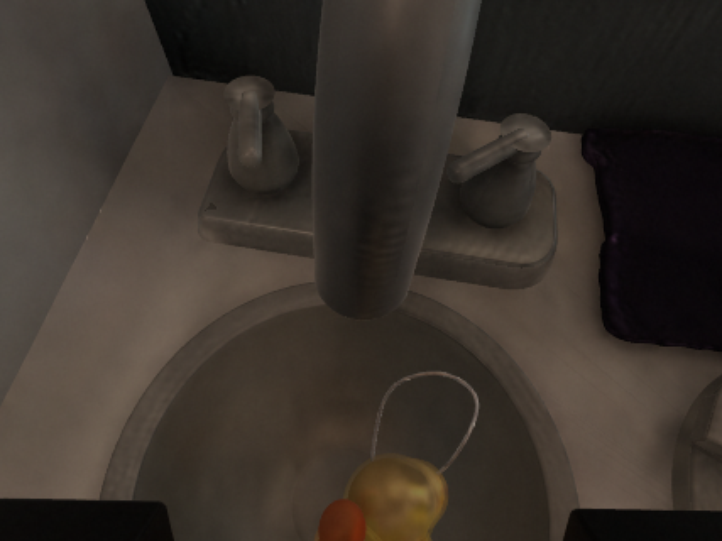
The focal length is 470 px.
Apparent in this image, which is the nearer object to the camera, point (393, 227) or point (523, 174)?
point (393, 227)

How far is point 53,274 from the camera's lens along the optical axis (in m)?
0.188

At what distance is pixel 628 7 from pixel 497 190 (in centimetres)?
9.4

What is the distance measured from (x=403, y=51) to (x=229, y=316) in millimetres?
155

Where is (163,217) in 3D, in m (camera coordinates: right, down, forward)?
(-0.088, -0.024, 0.212)

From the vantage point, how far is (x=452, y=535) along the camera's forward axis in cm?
19.8

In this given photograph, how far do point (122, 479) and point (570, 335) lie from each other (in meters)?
0.176

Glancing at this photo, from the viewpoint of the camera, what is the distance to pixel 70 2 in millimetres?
174

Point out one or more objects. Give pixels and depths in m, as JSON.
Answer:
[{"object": "tap handle", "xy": [508, 195], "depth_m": 0.180}, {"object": "yellow toy", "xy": [369, 514], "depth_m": 0.131}, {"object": "spout", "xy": [362, 257], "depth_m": 0.075}]

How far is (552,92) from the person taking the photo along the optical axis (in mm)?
230

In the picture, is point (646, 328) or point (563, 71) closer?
point (646, 328)

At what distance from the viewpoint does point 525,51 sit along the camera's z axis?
8.39 inches

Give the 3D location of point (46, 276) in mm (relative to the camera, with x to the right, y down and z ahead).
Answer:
(-122, 2, 185)

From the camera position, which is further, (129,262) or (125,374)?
(129,262)

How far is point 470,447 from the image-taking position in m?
0.203

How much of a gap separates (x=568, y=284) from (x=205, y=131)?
0.612ft

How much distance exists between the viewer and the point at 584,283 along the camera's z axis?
0.672ft

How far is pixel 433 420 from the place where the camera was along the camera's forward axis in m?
0.214
